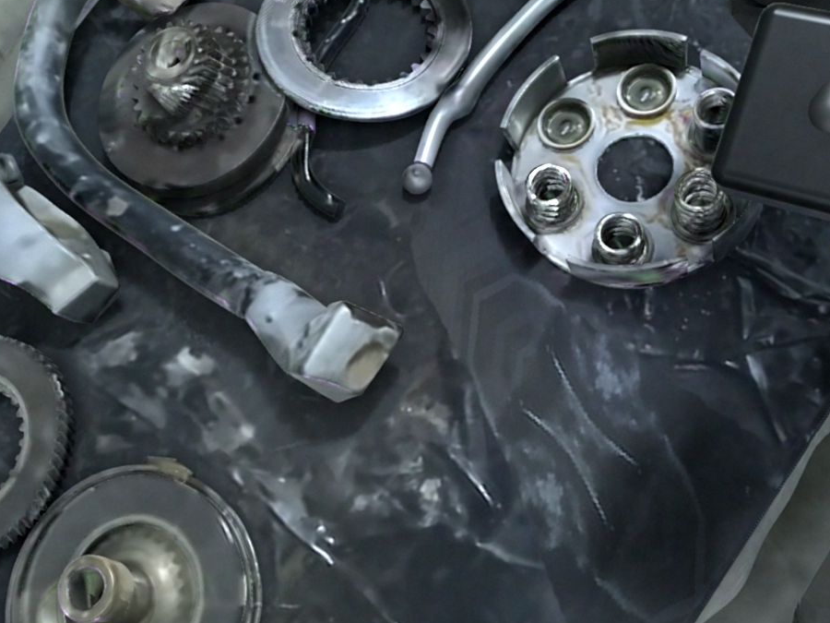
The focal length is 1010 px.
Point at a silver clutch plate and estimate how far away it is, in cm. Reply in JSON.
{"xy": [673, 46], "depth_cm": 42.1}
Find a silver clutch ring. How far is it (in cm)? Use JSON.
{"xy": [281, 17], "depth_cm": 46.5}
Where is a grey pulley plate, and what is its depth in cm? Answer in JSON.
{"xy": [172, 617], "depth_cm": 41.7}
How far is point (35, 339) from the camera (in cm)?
48.1
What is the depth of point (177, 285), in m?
0.47
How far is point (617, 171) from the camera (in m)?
0.43
